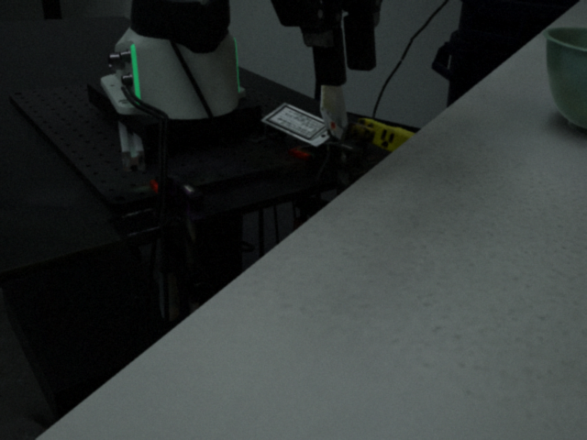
<question>Now determine: point (x=215, y=360) or point (x=62, y=268), which is farther from the camera? Return JSON.</question>
<answer>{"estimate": "point (x=62, y=268)"}</answer>
<question>What's the camera depth reading for point (x=127, y=291) in cm? Return JSON.</question>
<answer>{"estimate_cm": 154.3}</answer>
<question>How big is the depth gap between point (x=449, y=91) and point (x=422, y=157) in cm? Return JSON.</question>
<answer>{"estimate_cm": 163.8}</answer>
<question>What distance separates point (x=143, y=197) from the camera in cm? Return JSON.</question>
<answer>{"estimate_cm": 62.0}</answer>
